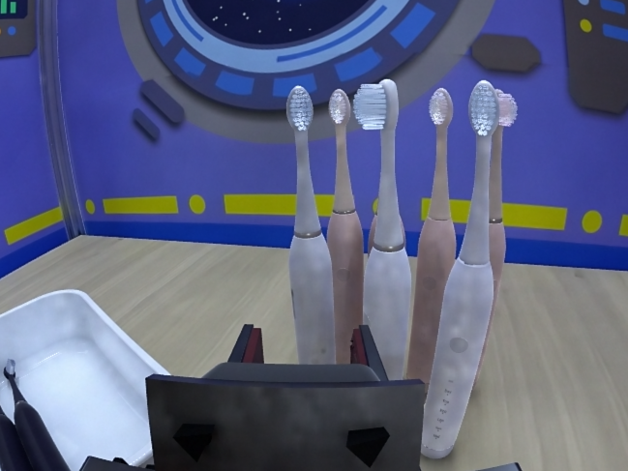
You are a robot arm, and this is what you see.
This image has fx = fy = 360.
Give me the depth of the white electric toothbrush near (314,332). The picture puts the white electric toothbrush near (314,332) at a depth of 197 mm.
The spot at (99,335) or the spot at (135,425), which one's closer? Weighing the spot at (135,425) against the spot at (99,335) for camera distance, the nearer is the spot at (135,425).
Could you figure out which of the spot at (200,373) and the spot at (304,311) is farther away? Of the two, the spot at (200,373) and the spot at (304,311), the farther is the spot at (200,373).
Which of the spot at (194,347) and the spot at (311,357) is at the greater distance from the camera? Measured from the camera, the farther of the spot at (194,347) and the spot at (311,357) is the spot at (194,347).
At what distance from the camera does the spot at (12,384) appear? The picture puts the spot at (12,384) at a depth of 214 mm.
